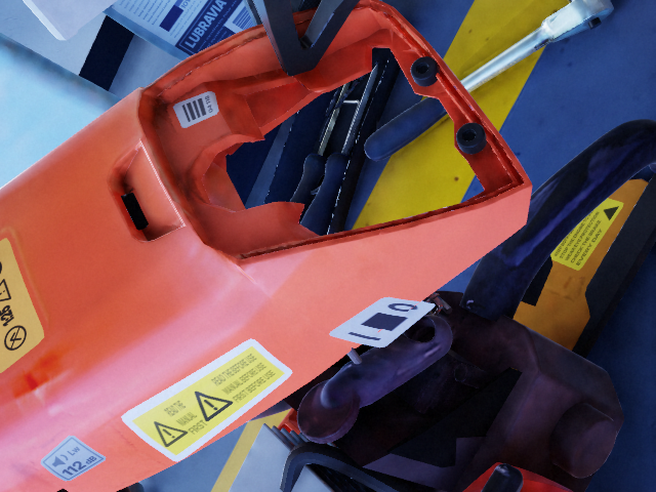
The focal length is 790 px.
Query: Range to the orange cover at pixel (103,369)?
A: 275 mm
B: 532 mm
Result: A
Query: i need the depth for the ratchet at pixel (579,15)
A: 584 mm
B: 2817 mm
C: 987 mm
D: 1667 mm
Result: A
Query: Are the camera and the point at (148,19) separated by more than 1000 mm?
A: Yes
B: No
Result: B
